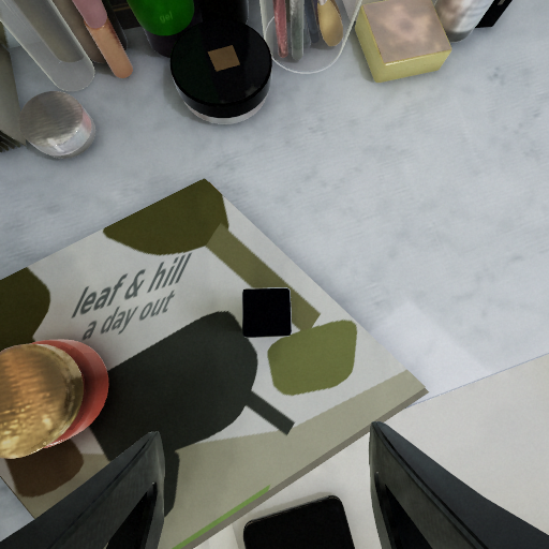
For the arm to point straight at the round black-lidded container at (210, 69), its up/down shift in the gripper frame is 0.157 metres up.
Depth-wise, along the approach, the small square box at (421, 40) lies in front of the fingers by 0.226 metres.
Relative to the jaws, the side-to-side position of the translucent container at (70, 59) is 0.146 metres left.
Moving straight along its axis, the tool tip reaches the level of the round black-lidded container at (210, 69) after 0.205 metres.
